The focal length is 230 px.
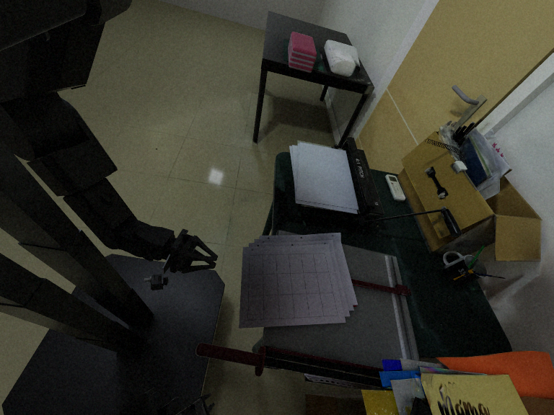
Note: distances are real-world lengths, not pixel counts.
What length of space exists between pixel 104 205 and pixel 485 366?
3.140 ft

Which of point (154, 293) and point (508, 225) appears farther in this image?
point (154, 293)

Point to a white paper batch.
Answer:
(324, 173)

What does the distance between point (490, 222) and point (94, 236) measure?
184.8 centimetres

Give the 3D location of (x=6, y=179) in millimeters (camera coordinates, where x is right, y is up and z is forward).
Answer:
(-332, 34, 281)

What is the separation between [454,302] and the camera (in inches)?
30.64

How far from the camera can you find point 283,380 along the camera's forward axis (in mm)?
1139

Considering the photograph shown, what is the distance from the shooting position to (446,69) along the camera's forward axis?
1.148 metres

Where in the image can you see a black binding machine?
[364,193]

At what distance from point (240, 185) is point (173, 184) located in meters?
0.495

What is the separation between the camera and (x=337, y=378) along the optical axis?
487 millimetres

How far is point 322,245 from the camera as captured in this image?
721mm

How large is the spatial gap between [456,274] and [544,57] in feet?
2.559

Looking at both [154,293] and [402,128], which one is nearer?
[154,293]

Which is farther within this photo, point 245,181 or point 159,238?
point 245,181

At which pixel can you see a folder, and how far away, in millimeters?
(473, 169), 842 millimeters

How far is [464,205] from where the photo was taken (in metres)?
0.753

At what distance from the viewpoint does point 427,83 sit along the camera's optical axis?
125.8cm

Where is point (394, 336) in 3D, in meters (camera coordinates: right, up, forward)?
(0.322, -0.354, 0.630)

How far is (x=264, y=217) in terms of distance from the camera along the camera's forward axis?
5.595ft
